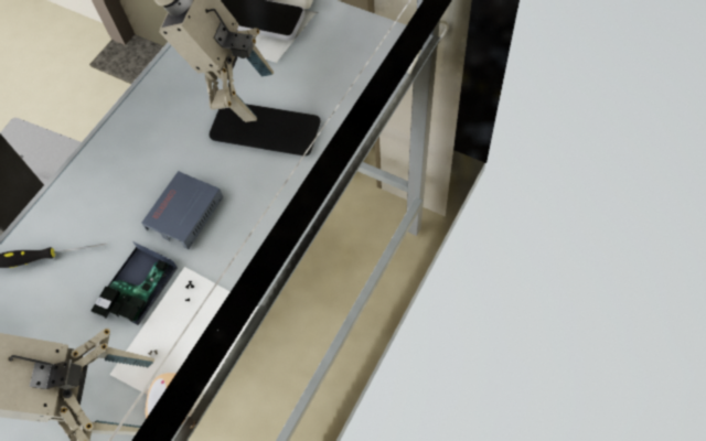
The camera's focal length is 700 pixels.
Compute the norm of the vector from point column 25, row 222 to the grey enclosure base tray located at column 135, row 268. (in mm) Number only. 193
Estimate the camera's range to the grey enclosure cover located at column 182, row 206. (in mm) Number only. 999
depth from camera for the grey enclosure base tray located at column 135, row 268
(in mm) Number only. 983
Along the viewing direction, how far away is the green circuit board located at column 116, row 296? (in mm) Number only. 951
